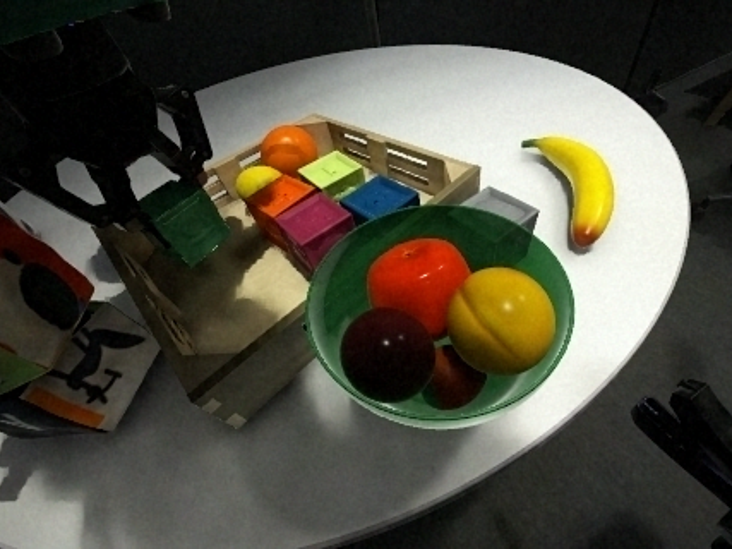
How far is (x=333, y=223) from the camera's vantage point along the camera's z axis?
0.28 m

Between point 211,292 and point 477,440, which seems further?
point 211,292

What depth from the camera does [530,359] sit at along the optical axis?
0.15 metres

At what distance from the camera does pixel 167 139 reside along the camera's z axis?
0.27 metres

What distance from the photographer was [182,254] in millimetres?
306

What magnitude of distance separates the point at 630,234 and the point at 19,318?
1.469ft

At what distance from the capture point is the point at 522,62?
0.60 meters

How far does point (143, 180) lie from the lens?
1.806 ft

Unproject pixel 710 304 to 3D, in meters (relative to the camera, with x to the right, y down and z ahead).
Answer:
(1.094, 0.095, 0.938)

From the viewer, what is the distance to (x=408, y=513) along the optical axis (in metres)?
0.19

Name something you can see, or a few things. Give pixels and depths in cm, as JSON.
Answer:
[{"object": "dark fruit", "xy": [407, 354], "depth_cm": 16.1}, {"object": "green cube", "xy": [198, 215], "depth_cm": 31.3}, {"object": "yellow banana", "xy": [588, 168], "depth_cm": 30.5}, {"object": "yellow fruit", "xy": [491, 314], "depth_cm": 15.7}]

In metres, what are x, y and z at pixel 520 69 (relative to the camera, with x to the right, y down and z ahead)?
(0.291, -0.382, 0.582)

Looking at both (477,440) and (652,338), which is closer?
(477,440)

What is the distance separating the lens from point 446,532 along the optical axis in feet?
2.41

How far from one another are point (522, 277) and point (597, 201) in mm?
180

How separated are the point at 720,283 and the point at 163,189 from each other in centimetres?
151.3

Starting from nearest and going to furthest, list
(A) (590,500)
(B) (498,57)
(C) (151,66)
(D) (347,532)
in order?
(D) (347,532)
(B) (498,57)
(A) (590,500)
(C) (151,66)

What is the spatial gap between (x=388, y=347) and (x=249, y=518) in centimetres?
14.7
